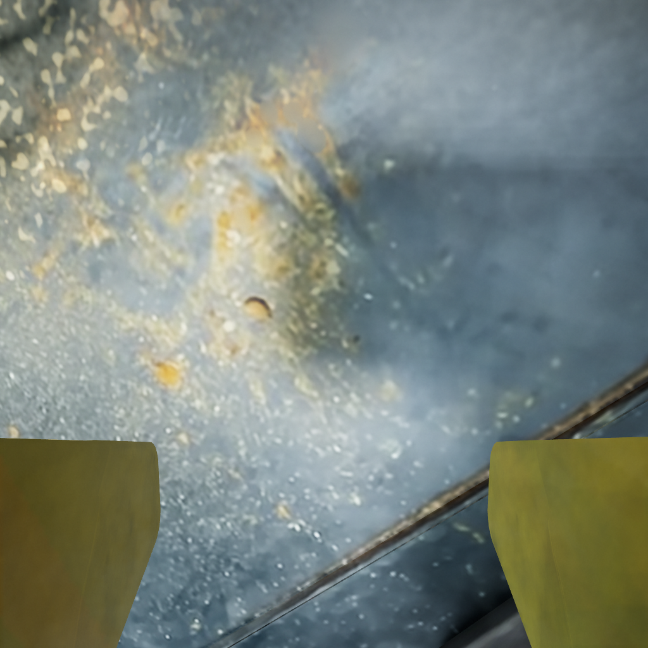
I'm checking: point 116,317 further than 80 mm from the camera?
1. Yes
2. No
1
For point 138,143 and point 536,79, whose distance to the camera is larger?
1. point 138,143
2. point 536,79
1
Are the camera and point 353,604 separated by more than 300 mm?
1. No
2. Yes
1
How far is point 212,623 from point 536,79?
1. 112 mm
2. 218 mm
2
Relative to the camera, is point 92,426 farther off than point 329,66?
1. No
2. Yes
2
how far is it point 353,604 to point 329,66
1. 360 mm
2. 83 mm
3. 173 mm
4. 40 mm
3
From the camera's point of view, is point 212,623 more than 500 mm away?
1. Yes
2. No
2
How far off is point 116,317 from point 138,143?
1. 59 mm
2. 105 mm
3. 33 mm
1
